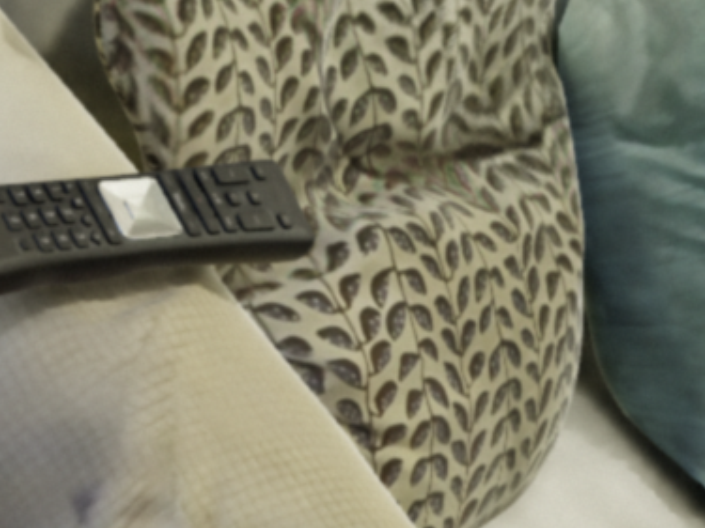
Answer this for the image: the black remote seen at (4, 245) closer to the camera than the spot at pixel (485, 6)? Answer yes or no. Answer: yes
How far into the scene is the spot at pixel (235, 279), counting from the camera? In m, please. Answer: I'd estimate 2.28 m.
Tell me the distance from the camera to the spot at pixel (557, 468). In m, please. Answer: 2.57 m or so.
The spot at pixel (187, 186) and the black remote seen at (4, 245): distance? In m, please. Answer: Best guess: 0.11 m.
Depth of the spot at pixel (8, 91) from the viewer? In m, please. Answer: Close to 2.12 m.
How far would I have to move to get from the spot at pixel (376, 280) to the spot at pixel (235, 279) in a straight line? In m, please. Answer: Roughly 0.08 m in a straight line.
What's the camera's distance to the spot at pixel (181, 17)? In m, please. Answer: Roughly 2.18 m from the viewpoint.
